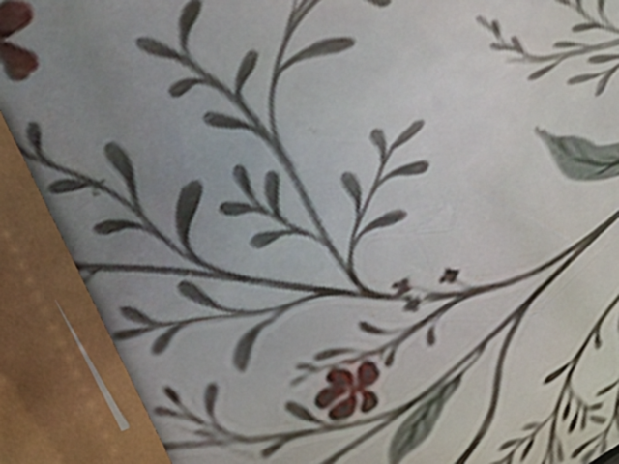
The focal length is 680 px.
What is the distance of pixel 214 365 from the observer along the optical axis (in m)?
0.15

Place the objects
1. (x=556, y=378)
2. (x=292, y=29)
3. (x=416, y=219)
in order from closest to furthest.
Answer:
(x=292, y=29) → (x=416, y=219) → (x=556, y=378)

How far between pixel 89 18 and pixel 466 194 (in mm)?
83

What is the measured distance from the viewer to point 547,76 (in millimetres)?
141

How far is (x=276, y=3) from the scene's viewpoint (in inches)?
4.90

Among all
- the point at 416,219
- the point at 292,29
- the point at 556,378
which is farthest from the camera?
the point at 556,378

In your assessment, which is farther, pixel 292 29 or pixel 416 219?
pixel 416 219

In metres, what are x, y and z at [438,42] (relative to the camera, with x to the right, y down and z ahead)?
(0.025, -0.037, 0.133)

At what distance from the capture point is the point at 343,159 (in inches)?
5.45

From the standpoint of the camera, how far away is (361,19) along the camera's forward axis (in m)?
0.13

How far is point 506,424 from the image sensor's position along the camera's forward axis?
175 millimetres

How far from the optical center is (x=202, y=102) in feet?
0.42

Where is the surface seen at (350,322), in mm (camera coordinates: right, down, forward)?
(9, 20, 153)

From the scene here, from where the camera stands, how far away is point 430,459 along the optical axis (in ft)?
0.57

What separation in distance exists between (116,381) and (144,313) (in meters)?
0.02

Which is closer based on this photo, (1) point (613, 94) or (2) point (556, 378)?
(1) point (613, 94)

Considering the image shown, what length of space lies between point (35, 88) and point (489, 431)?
133mm

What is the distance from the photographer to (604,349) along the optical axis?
172mm

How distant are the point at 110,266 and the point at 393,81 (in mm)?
67

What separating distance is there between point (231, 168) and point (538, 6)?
0.225 ft

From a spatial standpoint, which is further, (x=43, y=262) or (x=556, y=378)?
(x=556, y=378)

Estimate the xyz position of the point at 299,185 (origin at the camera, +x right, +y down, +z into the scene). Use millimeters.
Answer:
(-2, -10, 139)
